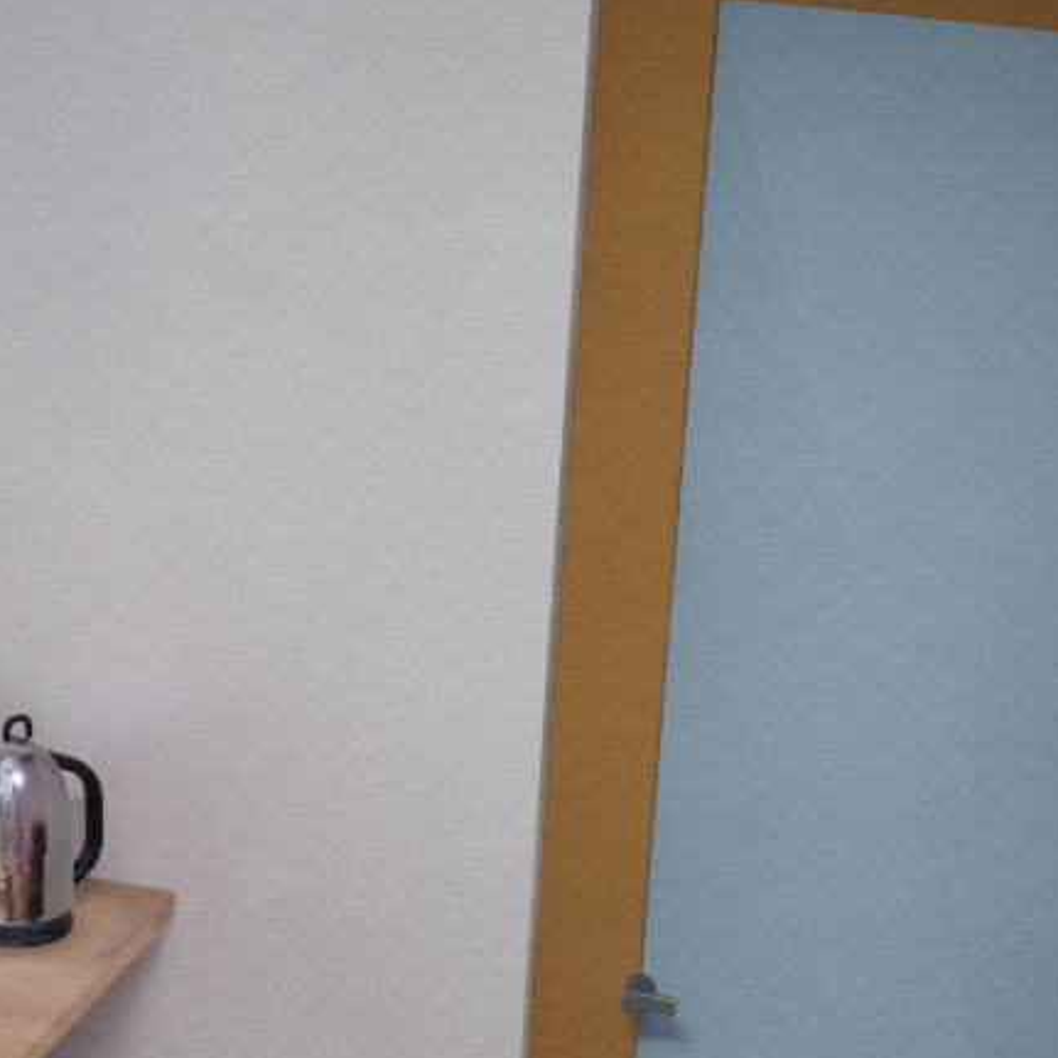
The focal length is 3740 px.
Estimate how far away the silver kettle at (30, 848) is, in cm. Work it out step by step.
Real size ≈ 24.4 cm
Edge pixels: (30, 719), (30, 946)
Size in the image = 946 − 719 = 227 px
Depth = focal length × real size ÷ size in the image = 3740 × 24.4 ÷ 227 = 402.0 cm
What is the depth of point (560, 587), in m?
3.921
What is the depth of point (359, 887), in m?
4.094
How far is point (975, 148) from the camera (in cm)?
362.3
